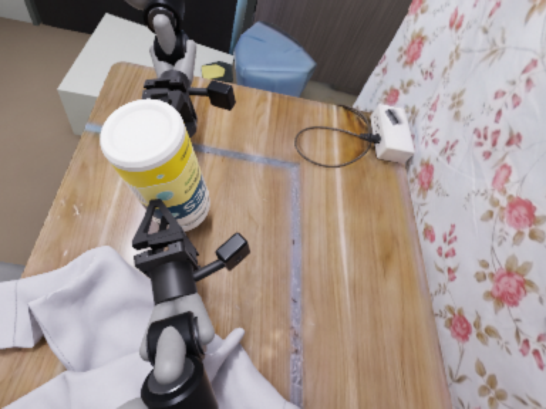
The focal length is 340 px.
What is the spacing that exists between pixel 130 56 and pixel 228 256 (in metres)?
1.53

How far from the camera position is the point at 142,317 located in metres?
0.52

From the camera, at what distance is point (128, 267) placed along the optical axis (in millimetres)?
517

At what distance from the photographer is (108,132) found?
417mm

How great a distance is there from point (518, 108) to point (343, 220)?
0.34 m

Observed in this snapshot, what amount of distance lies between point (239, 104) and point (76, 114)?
1.11 metres

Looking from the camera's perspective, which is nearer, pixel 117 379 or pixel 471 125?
pixel 117 379

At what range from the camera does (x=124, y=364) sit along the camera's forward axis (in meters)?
0.44

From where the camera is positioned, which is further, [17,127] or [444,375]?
[17,127]

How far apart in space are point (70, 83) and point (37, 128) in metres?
0.37

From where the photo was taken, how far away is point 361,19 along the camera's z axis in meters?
1.92

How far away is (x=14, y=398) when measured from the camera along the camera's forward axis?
0.44m

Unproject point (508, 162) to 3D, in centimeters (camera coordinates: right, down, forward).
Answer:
(36.2, -6.5, 56.2)

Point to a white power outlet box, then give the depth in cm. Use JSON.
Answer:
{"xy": [387, 125], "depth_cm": 82.9}

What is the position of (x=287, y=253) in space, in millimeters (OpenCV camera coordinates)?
(27, 94, 653)

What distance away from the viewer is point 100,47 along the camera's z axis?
1561 mm

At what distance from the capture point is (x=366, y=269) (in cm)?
68.0

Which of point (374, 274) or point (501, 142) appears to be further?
point (374, 274)
